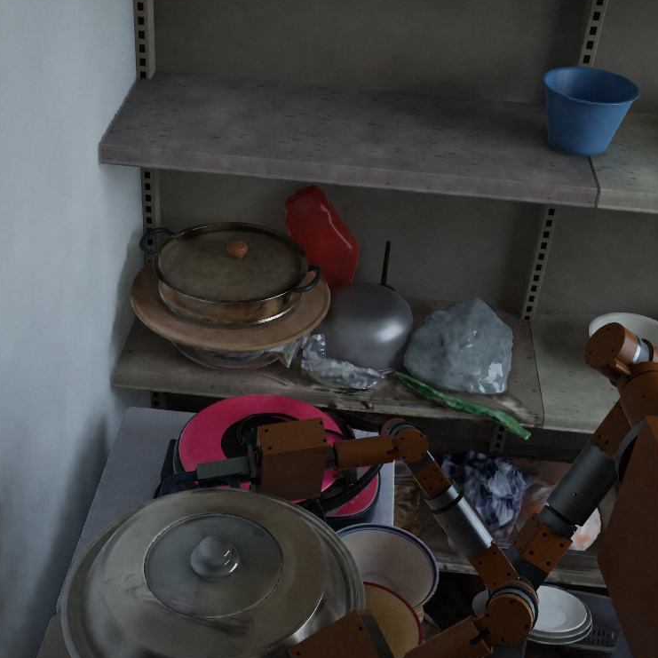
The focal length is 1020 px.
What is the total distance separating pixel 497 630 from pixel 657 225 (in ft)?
4.940

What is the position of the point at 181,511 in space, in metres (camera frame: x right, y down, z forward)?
(-0.180, 0.222, 1.229)

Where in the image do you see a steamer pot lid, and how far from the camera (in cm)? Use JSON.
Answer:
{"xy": [157, 592], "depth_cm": 112.1}

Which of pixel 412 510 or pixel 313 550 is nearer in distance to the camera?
pixel 313 550

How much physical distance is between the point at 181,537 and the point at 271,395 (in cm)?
76.1

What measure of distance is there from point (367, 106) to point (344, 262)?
0.378 meters

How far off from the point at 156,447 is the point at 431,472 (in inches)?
27.31

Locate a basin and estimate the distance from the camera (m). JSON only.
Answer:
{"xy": [572, 121], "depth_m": 1.881}

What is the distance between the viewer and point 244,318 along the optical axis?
204.3cm

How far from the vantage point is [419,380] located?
2.134 metres

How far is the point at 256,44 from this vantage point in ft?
6.885

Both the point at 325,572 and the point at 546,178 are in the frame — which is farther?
the point at 546,178

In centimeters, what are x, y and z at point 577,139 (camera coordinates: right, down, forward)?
(45.9, -34.8, 190.4)

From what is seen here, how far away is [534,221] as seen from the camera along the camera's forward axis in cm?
228.7

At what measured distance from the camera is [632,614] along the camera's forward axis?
1.266m

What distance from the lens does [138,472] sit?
1.893m

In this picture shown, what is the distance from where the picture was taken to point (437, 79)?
6.944 ft

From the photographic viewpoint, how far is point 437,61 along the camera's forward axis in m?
2.095

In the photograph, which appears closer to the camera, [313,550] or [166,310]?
[313,550]
